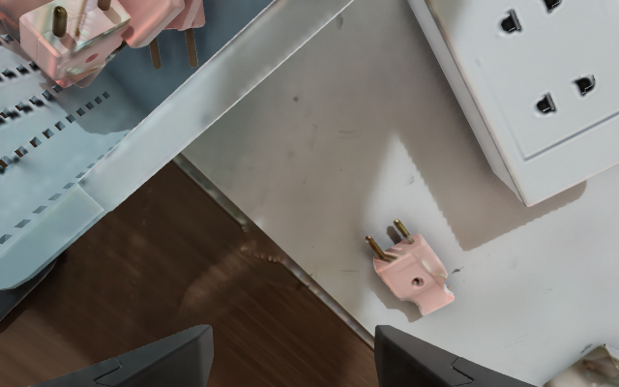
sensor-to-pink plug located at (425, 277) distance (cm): 25.5
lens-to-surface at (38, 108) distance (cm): 17.6
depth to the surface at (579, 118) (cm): 19.2
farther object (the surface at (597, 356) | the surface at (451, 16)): surface at (597, 356)
